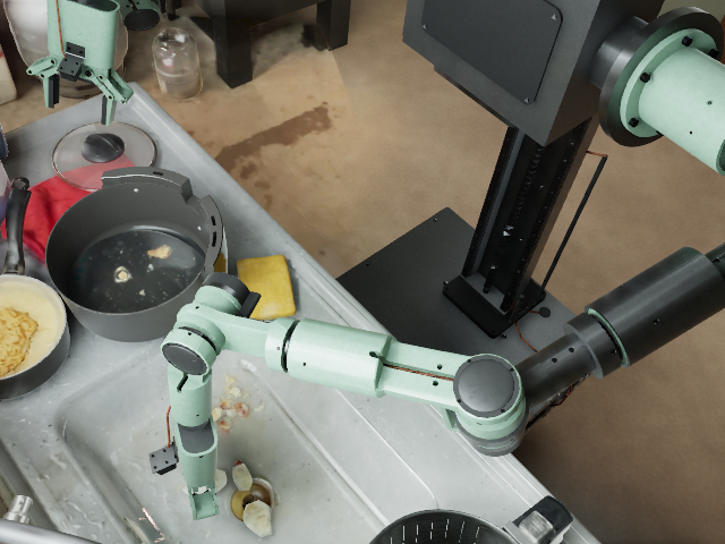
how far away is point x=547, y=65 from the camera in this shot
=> 88.9 centimeters
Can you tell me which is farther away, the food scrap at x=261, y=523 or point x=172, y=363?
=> the food scrap at x=261, y=523
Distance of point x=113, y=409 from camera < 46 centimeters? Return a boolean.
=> false
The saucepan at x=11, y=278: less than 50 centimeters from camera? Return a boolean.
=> false
